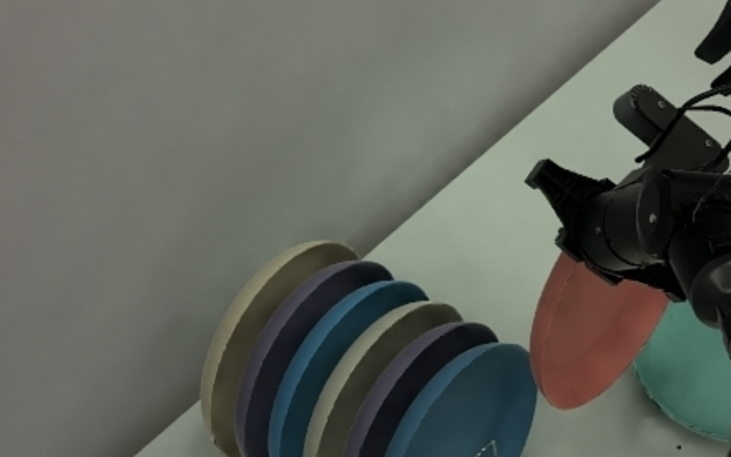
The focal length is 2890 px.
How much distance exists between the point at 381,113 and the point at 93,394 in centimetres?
35.6

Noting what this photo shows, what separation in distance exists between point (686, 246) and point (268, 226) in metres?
0.651

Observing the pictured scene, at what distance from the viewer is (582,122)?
8.659ft

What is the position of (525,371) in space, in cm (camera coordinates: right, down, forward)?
(13.0, 11.5, 232.9)

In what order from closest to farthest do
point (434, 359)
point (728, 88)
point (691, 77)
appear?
1. point (728, 88)
2. point (434, 359)
3. point (691, 77)

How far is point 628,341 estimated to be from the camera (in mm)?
2291

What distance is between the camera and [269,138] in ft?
7.828

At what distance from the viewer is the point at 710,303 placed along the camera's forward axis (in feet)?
6.064

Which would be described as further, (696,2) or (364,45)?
(696,2)

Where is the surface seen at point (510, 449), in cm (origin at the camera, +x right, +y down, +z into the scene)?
(11.9, 18.2, 237.0)

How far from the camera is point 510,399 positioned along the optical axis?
2.352 m

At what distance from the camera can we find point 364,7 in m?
2.392

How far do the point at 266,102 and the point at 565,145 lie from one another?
37.8 centimetres

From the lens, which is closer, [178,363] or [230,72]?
[230,72]

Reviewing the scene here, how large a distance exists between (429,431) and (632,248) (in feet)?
1.133

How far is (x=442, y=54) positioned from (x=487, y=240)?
0.558 feet

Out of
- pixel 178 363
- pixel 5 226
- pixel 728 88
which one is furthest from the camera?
pixel 178 363

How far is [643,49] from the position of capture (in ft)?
8.836

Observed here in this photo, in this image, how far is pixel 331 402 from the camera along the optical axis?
2.229 metres

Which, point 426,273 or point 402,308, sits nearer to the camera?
point 402,308

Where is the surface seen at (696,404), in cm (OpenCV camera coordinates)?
(27.9, 14.8, 242.5)

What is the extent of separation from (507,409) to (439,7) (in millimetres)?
366

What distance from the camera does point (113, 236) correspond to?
2283 mm
